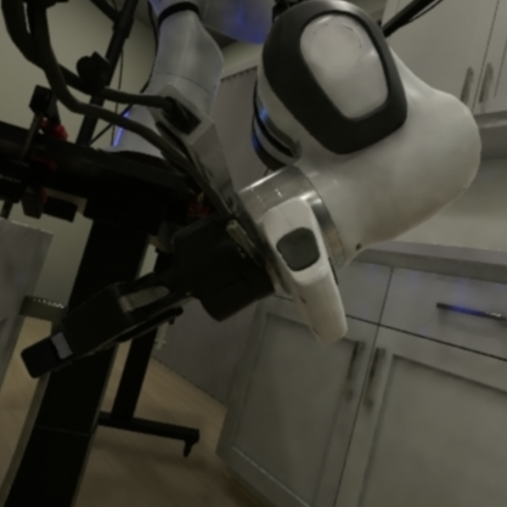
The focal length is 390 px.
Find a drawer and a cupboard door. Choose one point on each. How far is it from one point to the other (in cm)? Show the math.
Drawer: pixel (480, 325), depth ≈ 89.5 cm
Cupboard door: pixel (292, 444), depth ≈ 117.2 cm
Offset in the image plane ≈ 58.5 cm
Depth offset = 117.2 - 89.5 = 27.7 cm
Total distance = √(offset in the image plane² + depth offset²) = √(58.5² + 27.7²) = 64.7 cm
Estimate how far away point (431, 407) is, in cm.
93.0
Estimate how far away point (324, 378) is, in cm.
115.7
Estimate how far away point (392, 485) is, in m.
0.94
